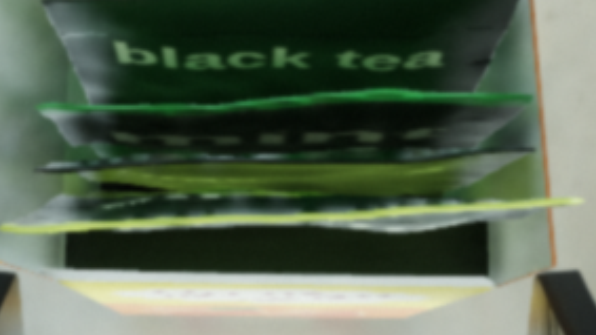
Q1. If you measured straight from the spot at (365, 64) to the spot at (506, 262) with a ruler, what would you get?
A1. Roughly 35 mm.

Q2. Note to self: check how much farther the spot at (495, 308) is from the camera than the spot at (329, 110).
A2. Roughly 131 mm.

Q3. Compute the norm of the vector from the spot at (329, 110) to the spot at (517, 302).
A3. Roughly 145 mm.

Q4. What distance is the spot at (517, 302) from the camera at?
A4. Roughly 287 mm.

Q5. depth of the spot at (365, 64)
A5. Roughly 173 mm.

